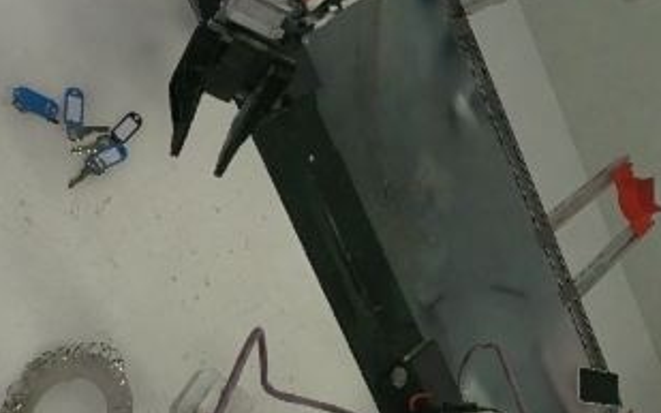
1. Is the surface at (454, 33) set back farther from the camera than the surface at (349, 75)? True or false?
true
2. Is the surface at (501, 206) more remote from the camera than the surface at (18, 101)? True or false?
true
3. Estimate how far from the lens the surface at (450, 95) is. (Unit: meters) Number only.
1.178
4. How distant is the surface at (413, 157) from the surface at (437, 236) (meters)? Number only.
0.137
